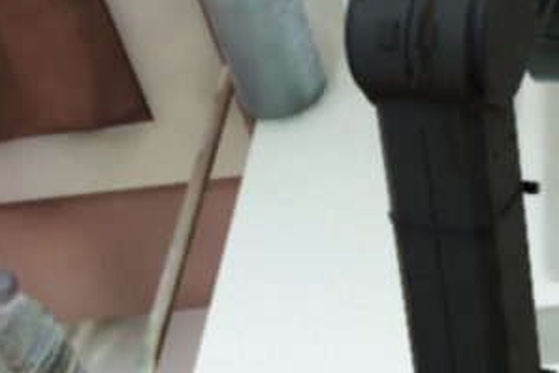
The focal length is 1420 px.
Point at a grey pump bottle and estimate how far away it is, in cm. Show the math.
Pixel: (271, 0)
Opposite edges: (220, 47), (307, 15)
Size in the image = √((307 − 220)² + (47 − 15)²) = 93 px
Real size ≈ 7.2 cm
Depth = focal length × real size ÷ size in the image = 1420 × 7.2 ÷ 93 = 109.9 cm
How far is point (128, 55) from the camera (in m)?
1.325
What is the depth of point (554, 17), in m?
0.728
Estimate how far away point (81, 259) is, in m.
1.515
